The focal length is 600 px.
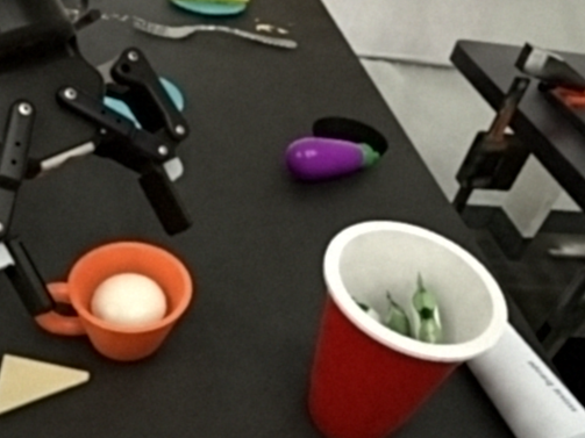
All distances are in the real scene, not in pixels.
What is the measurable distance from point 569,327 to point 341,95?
0.982 feet

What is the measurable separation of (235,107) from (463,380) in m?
0.314

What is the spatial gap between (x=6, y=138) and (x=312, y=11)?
24.07 inches

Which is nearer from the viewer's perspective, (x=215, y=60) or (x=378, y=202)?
(x=378, y=202)

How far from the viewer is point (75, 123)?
0.943 feet

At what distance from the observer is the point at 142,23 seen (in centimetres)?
63.4

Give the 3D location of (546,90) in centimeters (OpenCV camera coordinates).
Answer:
(28.9, -14.9, 71.7)

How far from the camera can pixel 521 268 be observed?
1.723m

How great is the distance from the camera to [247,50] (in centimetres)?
65.5

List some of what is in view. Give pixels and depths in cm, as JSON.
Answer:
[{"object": "fork", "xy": [172, 30], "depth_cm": 64.8}, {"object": "purple toy eggplant", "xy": [298, 155], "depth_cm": 45.9}]

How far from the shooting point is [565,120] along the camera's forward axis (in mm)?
673

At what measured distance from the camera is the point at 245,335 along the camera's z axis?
34.7 centimetres

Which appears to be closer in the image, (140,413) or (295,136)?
(140,413)

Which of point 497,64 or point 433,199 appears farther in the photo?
point 497,64

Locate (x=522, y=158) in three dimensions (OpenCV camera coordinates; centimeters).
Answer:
(25.9, -6.9, 70.6)

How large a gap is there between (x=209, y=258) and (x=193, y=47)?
1.075 ft

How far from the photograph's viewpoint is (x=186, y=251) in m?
0.388

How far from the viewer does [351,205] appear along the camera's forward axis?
18.57 inches
